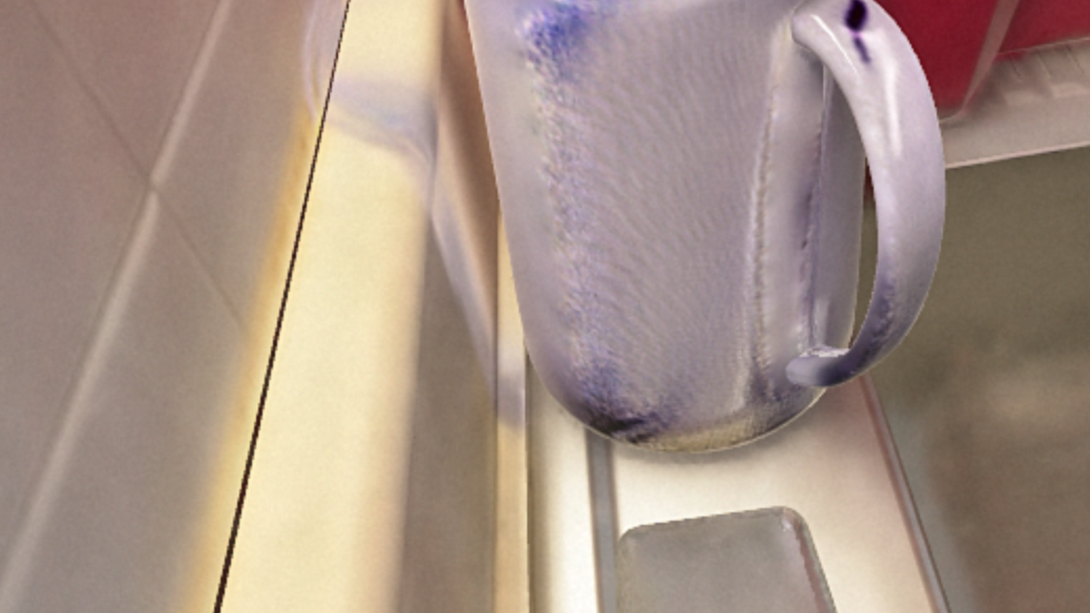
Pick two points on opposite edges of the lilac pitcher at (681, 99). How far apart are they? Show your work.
Physical size ≈ 10.2 cm
Edge pixels: (489, 136), (915, 55)
Apparent size = sqrt((915 - 489)^2 + (136 - 55)^2) = 434 px
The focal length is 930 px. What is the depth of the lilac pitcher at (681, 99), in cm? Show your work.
Depth = focal length * physical size / apparent size = 930 * 10.2 / 434 = 21.9 cm
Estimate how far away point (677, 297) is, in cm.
23.2
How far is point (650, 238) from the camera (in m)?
0.220
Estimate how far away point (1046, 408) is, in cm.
44.2
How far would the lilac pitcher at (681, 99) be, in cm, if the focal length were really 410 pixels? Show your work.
Depth = focal length * physical size / apparent size = 410 * 10.2 / 434 = 9.6 cm
